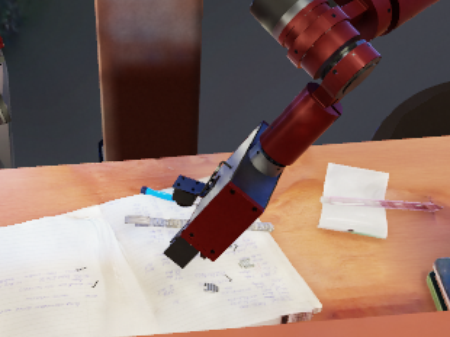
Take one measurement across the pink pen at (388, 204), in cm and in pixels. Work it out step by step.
Real size ≈ 14.9 cm
Endpoints: (320, 199), (443, 208)
Apparent size = sqrt((443 - 320)^2 + (208 - 199)^2) = 123 px
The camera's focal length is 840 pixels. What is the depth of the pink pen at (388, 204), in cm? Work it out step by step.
Distance from the camera = focal length * real size / apparent size = 840 * 14.9 / 123 = 101.8 cm
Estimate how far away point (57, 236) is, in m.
1.001
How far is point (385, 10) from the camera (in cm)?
79.0
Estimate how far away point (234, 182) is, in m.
0.799
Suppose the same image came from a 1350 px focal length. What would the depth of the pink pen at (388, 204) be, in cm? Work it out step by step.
Distance from the camera = focal length * real size / apparent size = 1350 * 14.9 / 123 = 163.5 cm
